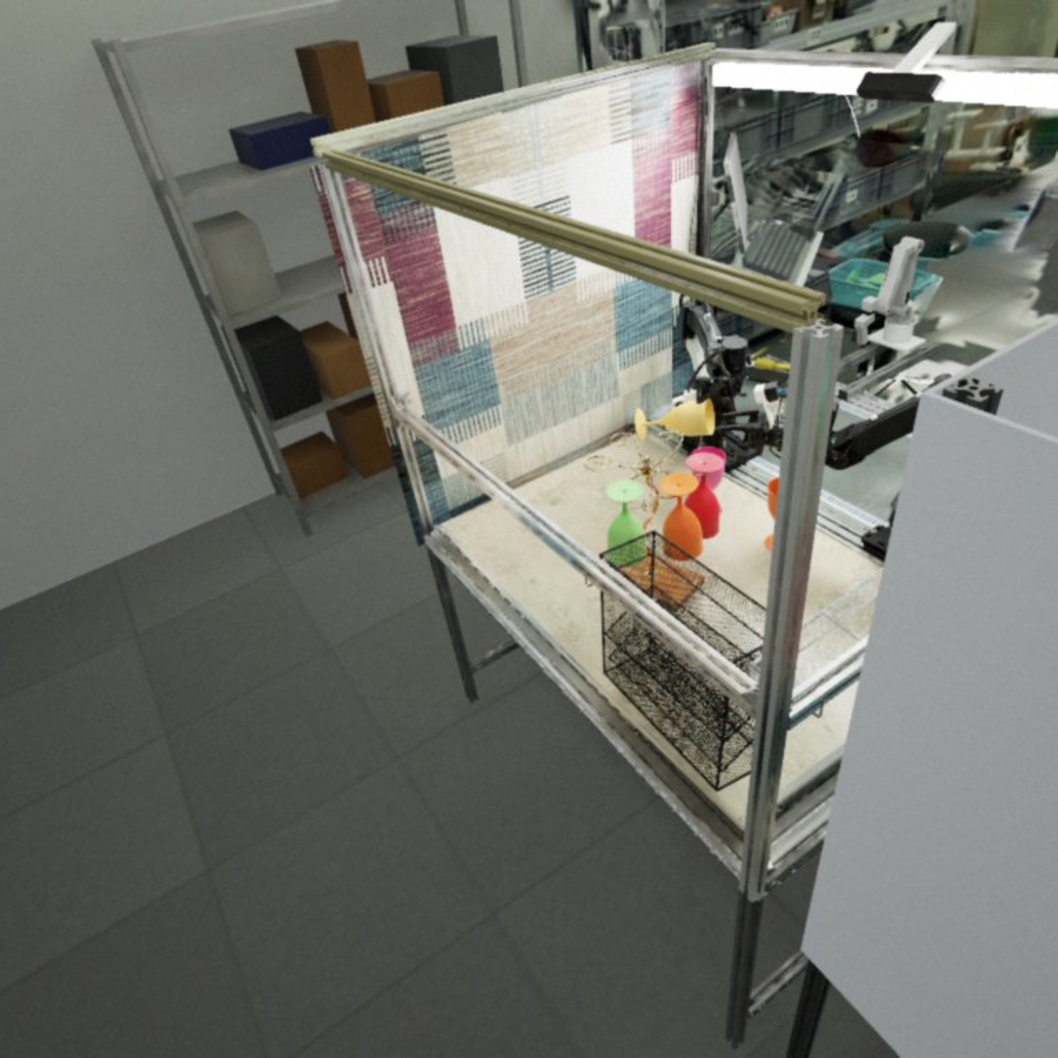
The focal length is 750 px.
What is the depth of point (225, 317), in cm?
276.7
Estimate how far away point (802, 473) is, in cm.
72.3
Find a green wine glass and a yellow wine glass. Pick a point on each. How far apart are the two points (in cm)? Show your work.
Green wine glass: pixel (633, 492), depth ≈ 147.2 cm
Yellow wine glass: pixel (701, 424), depth ≈ 168.2 cm
Offset across the image ≈ 24.6 cm
Depth offset = 168.2 - 147.2 = 21.0 cm
Total distance = √(offset across the image² + depth offset²) = √(24.6² + 21.0²) = 32.3 cm
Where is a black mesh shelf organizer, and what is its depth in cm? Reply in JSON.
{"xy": [626, 650], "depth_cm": 134.3}
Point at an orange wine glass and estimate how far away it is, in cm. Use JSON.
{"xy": [679, 522], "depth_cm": 150.1}
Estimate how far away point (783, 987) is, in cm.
162.2
